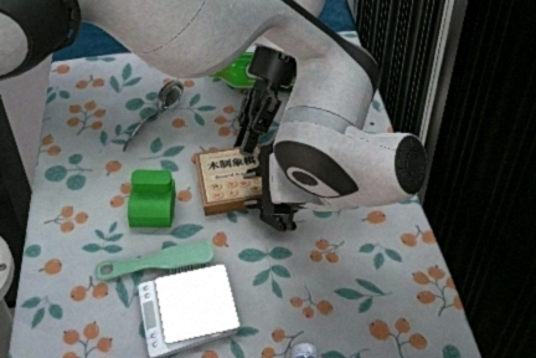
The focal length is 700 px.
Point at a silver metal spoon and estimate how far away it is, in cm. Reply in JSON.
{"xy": [166, 96], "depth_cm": 124.2}
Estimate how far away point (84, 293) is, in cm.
96.3
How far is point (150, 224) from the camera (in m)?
1.05
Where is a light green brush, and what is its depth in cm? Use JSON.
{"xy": [161, 261], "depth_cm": 98.8}
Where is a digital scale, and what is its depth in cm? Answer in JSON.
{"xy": [189, 317], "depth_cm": 92.8}
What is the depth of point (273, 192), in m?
0.88
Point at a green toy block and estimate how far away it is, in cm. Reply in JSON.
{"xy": [160, 188], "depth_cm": 104.5}
